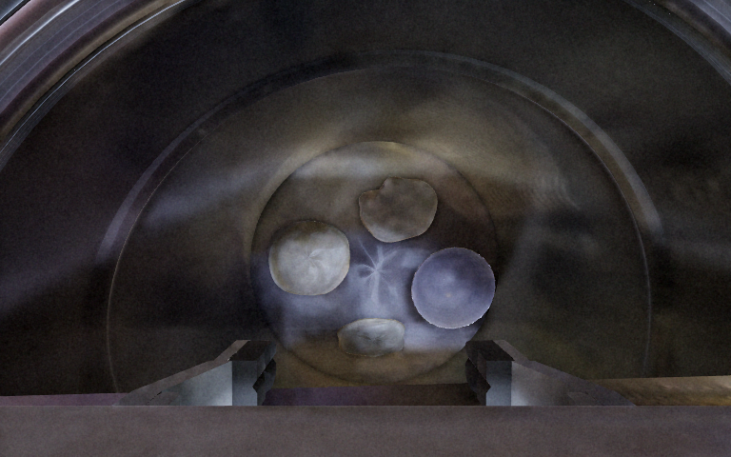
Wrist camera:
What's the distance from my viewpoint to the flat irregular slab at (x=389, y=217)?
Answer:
43 cm.
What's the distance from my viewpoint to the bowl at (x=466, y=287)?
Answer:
45 cm.
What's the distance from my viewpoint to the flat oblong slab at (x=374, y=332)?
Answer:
46 cm.
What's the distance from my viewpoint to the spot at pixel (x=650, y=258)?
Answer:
21 cm.
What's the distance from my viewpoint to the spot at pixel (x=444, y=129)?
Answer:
31 cm.
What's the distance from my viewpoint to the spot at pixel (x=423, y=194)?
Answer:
43 cm.
